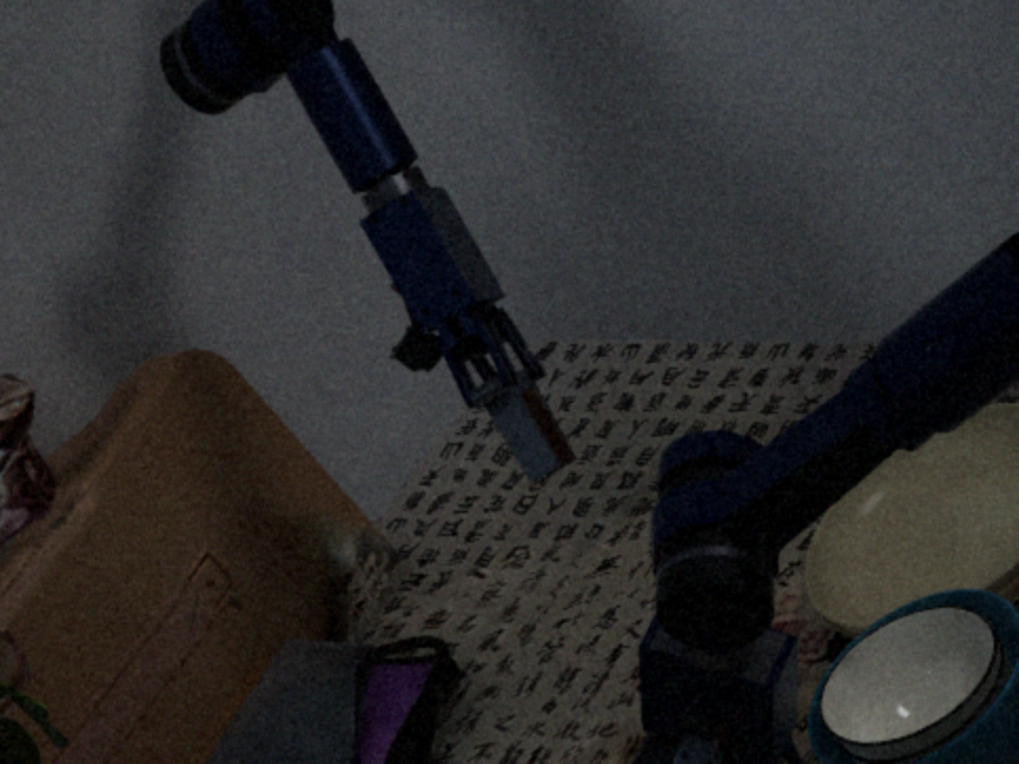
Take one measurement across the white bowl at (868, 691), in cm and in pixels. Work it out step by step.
Actual size: about 11.5 cm
Edges: (831, 735), (993, 627)
Apparent size = sqrt((993 - 831)^2 + (735 - 627)^2) = 195 px
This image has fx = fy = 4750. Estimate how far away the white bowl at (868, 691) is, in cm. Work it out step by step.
Distance from the camera = focal length * actual size / apparent size = 4750 * 11.5 / 195 = 280.1 cm
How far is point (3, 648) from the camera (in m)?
2.98
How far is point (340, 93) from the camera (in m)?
2.97
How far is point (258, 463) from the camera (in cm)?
330.8
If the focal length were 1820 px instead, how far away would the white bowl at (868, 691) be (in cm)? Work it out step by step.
Distance from the camera = focal length * actual size / apparent size = 1820 * 11.5 / 195 = 107.3 cm
